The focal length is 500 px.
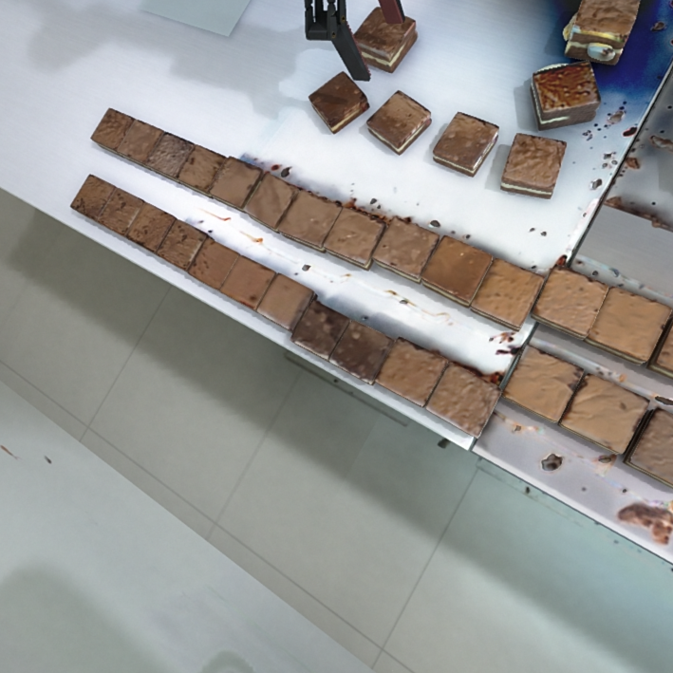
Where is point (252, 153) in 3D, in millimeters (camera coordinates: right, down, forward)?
(-112, -245, 669)

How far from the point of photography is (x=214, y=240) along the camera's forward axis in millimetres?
652

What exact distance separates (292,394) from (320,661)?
0.676m

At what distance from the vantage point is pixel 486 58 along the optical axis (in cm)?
61.1

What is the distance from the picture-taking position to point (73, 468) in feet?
4.731

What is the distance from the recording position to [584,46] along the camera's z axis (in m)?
0.563

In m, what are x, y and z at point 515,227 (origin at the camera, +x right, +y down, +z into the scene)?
(0.198, -0.121, 0.556)

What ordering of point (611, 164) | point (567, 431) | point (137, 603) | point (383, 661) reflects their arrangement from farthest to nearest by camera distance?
1. point (383, 661)
2. point (137, 603)
3. point (611, 164)
4. point (567, 431)

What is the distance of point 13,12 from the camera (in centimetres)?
86.5

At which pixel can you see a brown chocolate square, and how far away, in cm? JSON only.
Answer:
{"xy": [564, 99], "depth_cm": 54.0}

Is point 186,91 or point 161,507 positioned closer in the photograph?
point 186,91

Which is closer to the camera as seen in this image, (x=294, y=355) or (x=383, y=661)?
(x=383, y=661)

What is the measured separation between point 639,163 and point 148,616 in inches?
44.25

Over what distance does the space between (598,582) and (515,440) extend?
3.079 feet

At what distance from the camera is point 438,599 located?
1272 mm

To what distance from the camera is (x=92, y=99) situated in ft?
2.524

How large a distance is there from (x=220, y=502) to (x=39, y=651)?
706mm

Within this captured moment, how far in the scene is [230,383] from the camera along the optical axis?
1.552 metres
